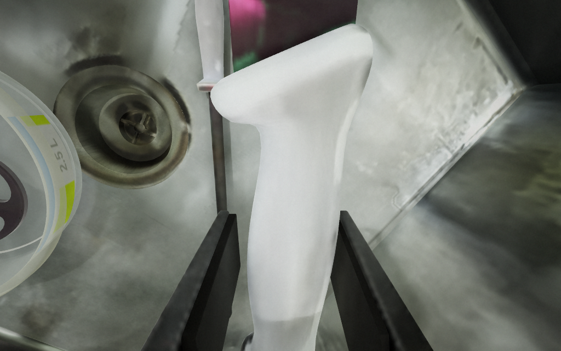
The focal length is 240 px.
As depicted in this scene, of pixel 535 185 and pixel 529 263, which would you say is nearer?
pixel 529 263

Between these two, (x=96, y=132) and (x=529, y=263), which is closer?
(x=529, y=263)

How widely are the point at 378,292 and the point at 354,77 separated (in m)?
0.06

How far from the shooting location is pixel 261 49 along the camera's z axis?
64 mm

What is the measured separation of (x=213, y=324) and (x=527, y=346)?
0.22m

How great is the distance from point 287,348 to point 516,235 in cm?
22.4

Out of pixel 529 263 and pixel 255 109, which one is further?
pixel 529 263

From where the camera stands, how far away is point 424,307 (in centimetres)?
22.0

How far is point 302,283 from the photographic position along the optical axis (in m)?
0.08

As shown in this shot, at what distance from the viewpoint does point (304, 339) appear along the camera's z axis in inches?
3.67

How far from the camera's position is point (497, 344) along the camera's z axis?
17.0 cm

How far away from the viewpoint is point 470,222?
23.3 cm

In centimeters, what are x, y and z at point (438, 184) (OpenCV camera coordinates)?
(19.3, 1.0, 28.9)

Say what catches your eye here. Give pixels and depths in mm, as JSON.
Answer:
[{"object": "drain", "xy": [105, 124], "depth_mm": 259}, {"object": "white handled knife", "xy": [292, 221], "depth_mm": 72}, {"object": "dark wheel plate", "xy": [13, 207], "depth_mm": 224}, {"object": "honing steel", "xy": [210, 29], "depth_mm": 196}]

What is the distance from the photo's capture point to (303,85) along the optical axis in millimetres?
60

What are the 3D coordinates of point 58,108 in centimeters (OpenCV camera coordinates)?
(-20.9, -6.3, 22.1)

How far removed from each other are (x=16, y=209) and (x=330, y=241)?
12.06 inches

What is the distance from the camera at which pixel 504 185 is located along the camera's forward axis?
229 mm
